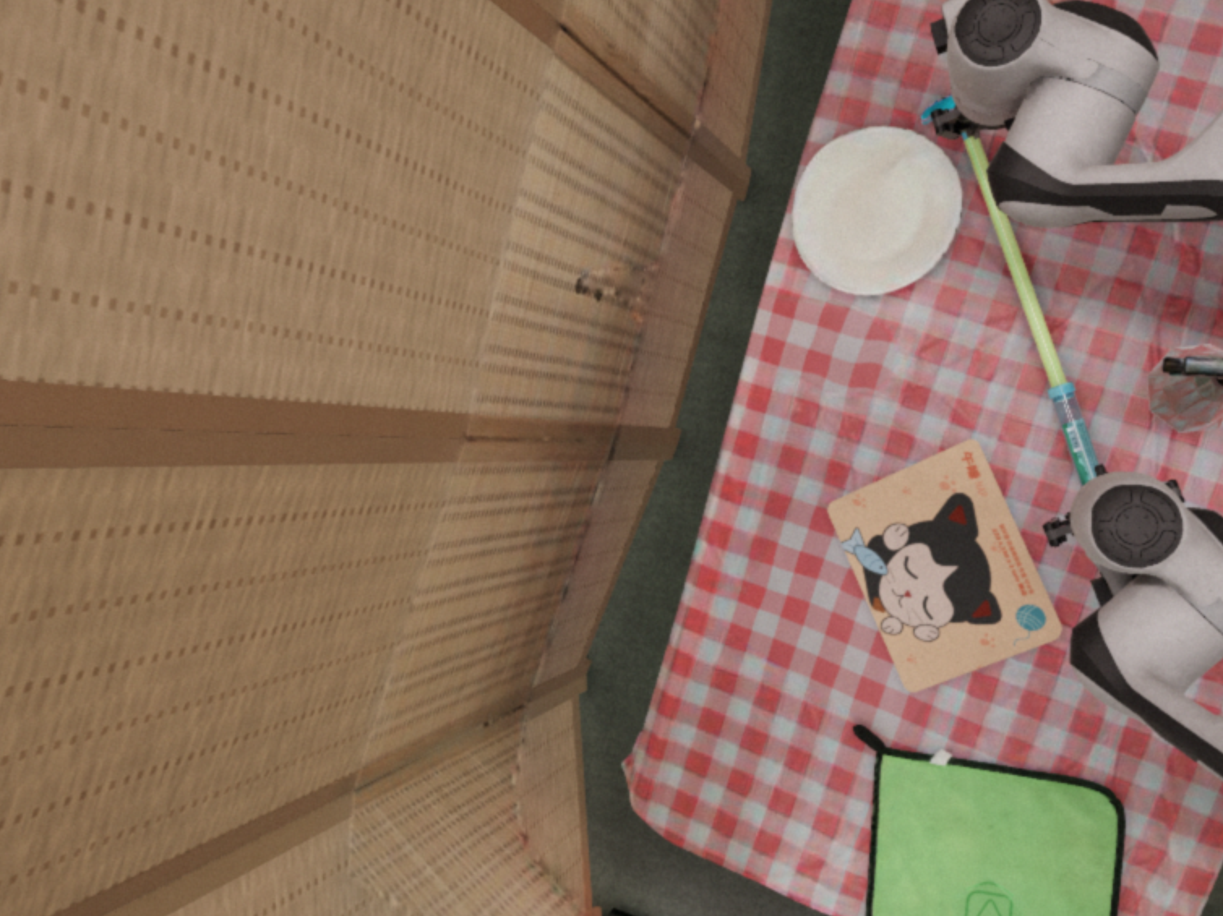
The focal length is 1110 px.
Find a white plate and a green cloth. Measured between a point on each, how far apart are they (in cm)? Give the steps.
White plate: at (904, 222), depth ≈ 136.9 cm
Green cloth: at (969, 886), depth ≈ 137.1 cm
Offset across the image ≈ 82.2 cm
Depth offset = 137.1 - 136.9 = 0.2 cm
Straight-line distance = √(offset across the image² + depth offset²) = √(82.2² + 0.2²) = 82.2 cm
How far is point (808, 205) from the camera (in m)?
1.40
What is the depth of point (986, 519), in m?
1.35
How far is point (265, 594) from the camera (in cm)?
111.4
